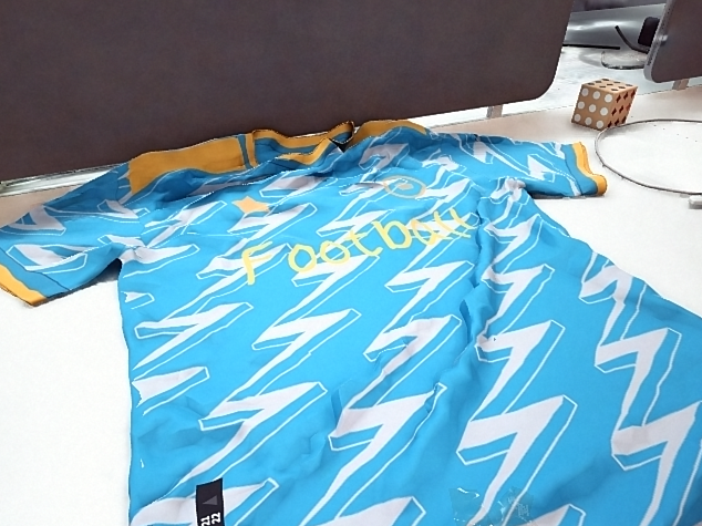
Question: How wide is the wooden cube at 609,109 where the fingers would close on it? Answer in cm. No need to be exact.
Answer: about 8cm

